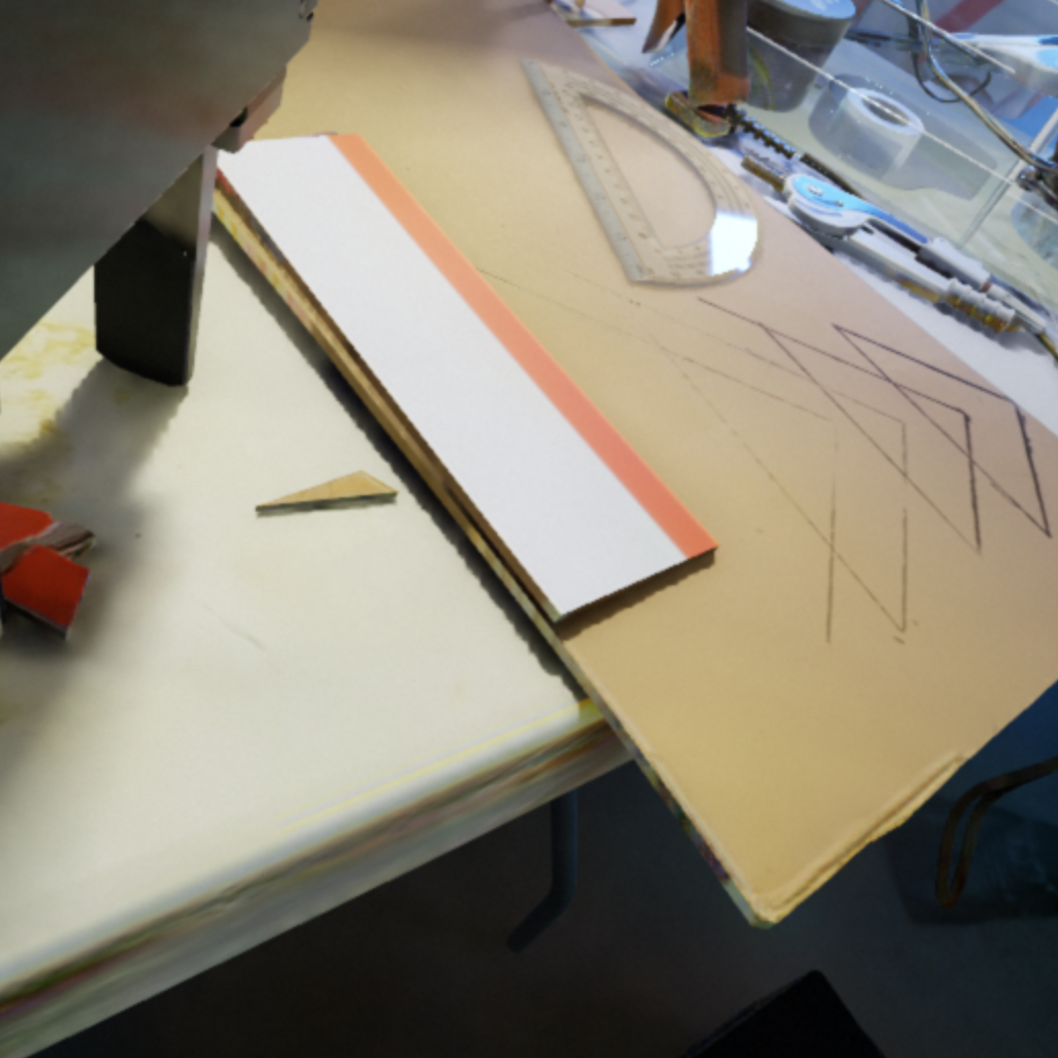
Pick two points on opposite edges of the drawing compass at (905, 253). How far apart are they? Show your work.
Actual size ≈ 14.7 cm
Opposite edges: (740, 166), (1045, 327)
Size in the image = sqrt((1045 - 740)^2 + (327 - 166)^2) = 345 px
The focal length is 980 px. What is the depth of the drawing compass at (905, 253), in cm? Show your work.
Distance = focal length * actual size / size in the image = 980 * 14.7 / 345 = 41.8 cm
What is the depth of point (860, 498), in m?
0.303
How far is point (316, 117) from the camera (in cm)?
35.0
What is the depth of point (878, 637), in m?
0.268
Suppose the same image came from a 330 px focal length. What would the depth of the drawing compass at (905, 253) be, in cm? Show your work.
Distance = focal length * actual size / size in the image = 330 * 14.7 / 345 = 14.1 cm
